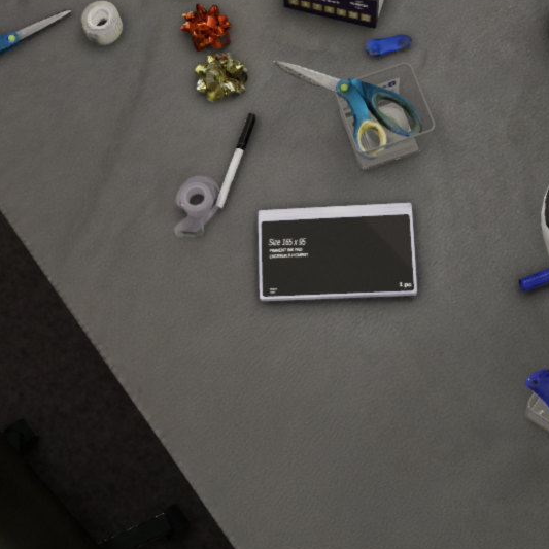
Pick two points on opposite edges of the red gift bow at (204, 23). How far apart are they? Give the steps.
Physical size ≈ 6.3 cm
Opposite edges: (195, 10), (221, 47)
Apparent size = √((221 - 195)² + (47 - 10)²) = 45 px
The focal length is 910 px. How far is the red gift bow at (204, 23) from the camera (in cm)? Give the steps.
Distance = focal length × physical size / apparent size = 910 × 6.3 / 45 = 127.4 cm
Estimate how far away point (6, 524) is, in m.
1.38
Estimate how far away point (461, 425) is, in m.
1.07
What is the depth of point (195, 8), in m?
1.28
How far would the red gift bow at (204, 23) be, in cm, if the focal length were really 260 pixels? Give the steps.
Distance = focal length × physical size / apparent size = 260 × 6.3 / 45 = 36.4 cm
